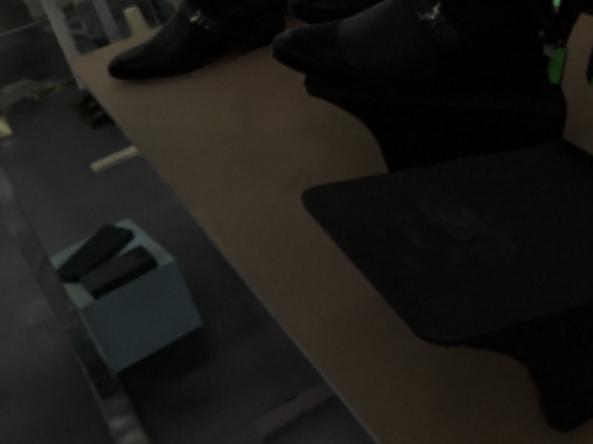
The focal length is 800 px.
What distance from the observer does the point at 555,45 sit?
676 millimetres

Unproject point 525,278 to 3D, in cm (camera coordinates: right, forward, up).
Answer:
(14.4, 49.1, -3.6)

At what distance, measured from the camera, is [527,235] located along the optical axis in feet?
1.766

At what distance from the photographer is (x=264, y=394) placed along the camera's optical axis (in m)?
1.873

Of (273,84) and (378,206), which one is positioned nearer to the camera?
(378,206)

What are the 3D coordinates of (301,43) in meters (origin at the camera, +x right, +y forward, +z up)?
(0.005, 0.760, 0.171)

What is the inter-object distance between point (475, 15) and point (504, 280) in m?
0.314

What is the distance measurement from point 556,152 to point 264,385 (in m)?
1.343

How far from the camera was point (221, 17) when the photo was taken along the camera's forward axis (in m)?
1.178

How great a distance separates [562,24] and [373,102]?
185mm

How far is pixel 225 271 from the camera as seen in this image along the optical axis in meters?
2.318

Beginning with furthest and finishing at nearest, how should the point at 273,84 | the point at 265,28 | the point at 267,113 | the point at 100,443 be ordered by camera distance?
the point at 100,443 → the point at 265,28 → the point at 273,84 → the point at 267,113

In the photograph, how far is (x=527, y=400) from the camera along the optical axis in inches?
21.39

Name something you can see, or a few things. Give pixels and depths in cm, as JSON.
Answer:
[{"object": "black shoe stand", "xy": [560, 267], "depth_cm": 50.2}]

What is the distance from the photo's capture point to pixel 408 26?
72.7 centimetres

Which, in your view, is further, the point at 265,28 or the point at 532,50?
the point at 265,28

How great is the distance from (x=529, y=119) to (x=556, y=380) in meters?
0.318

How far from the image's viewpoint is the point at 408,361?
60.4cm
